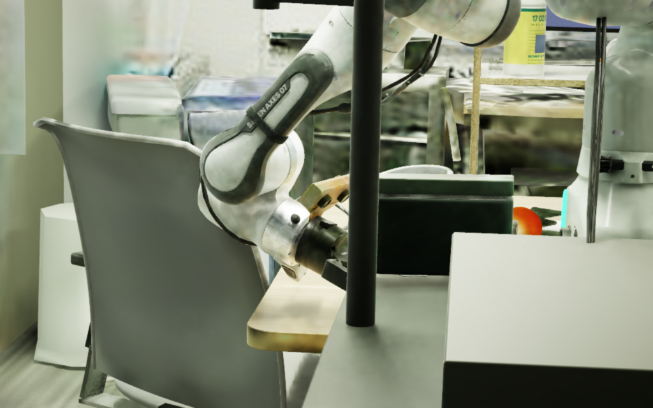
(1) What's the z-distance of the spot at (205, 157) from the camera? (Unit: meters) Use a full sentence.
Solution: The camera is separated from the spot at (205, 157) by 2.14 meters.
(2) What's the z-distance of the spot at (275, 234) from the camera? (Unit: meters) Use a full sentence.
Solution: The camera is separated from the spot at (275, 234) by 2.20 meters.
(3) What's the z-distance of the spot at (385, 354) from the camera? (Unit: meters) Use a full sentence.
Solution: The camera is separated from the spot at (385, 354) by 1.55 meters.
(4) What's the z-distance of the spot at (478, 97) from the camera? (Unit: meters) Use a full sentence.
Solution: The camera is separated from the spot at (478, 97) by 2.56 meters.
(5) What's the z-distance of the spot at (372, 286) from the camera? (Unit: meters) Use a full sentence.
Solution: The camera is separated from the spot at (372, 286) by 1.65 meters.
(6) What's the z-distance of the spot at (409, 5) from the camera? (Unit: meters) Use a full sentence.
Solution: The camera is separated from the spot at (409, 5) by 1.94 meters.
